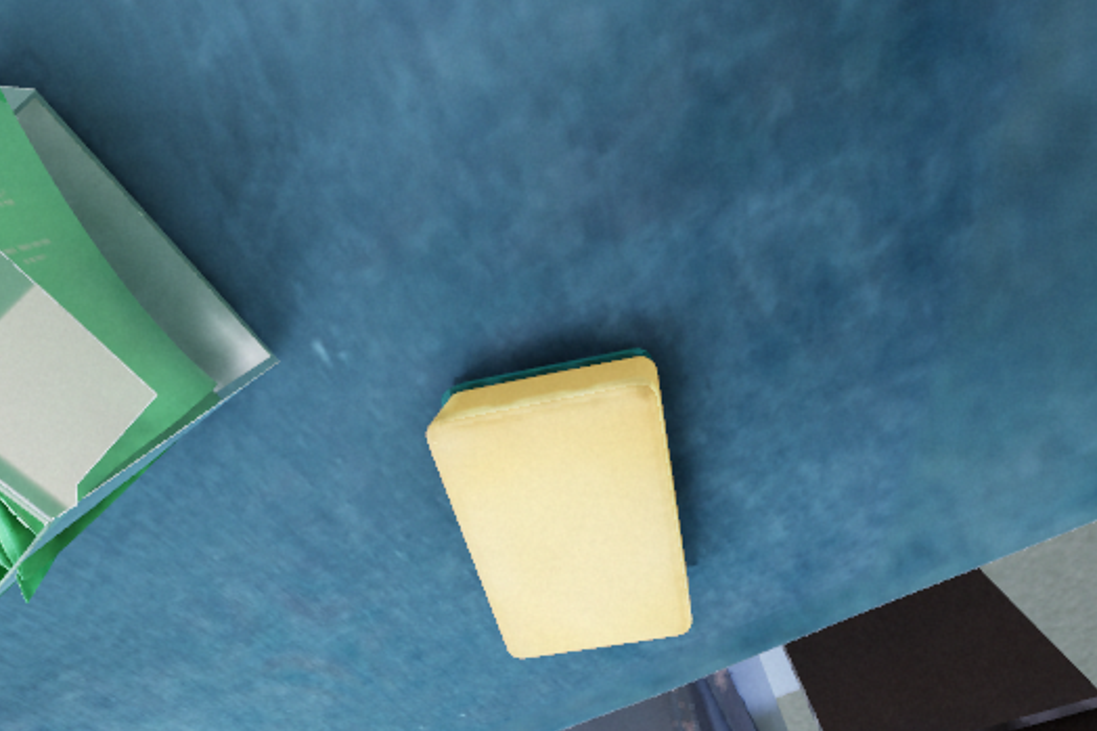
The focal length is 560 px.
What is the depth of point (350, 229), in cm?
17.3
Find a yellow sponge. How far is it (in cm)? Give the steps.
Location: (551, 512)
Edge pixels: (458, 521), (673, 489)
Span in the image = sqrt((673 - 458)^2 + (521 - 489)^2) = 217 px
Physical span: about 7.2 cm
Depth = focal length * physical span / span in the image = 560 * 7.2 / 217 = 18.6 cm
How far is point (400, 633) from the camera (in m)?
0.258
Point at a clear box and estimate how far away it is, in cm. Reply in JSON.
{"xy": [17, 348], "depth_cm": 8.9}
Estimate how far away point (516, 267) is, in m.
0.180
